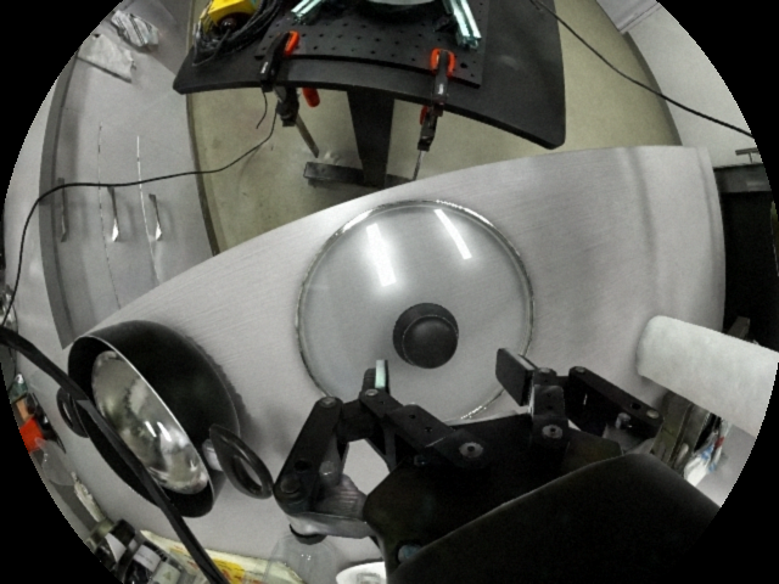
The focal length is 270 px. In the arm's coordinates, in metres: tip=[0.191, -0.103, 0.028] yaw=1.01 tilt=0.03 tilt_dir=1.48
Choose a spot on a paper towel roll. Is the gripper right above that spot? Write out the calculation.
Paper towel roll: pixel (691, 349)
Going straight down, the gripper lands at: (428, 341)
Error right in the image ≈ 0.362 m
Error up in the image ≈ -0.054 m
Image right, in the arm's axes = (cos(yaw), sin(yaw)) = (cos(1.01), sin(1.01)) = (0.532, 0.847)
Image up, in the arm's axes = (-sin(yaw), cos(yaw)) = (-0.847, 0.532)
Move = error right × image right + error up × image up = 0.362 × (0.532, 0.847) + (-0.054) × (-0.847, 0.532) = (0.238, 0.278) m
New position = tip + move = (0.191, -0.103) + (0.238, 0.278) = (0.429, 0.175) m
Length of the move = √(0.238² + 0.278²) = 0.366 m
Lined up (within 0.02 m)? 0.366 ≥ 0.02, so no
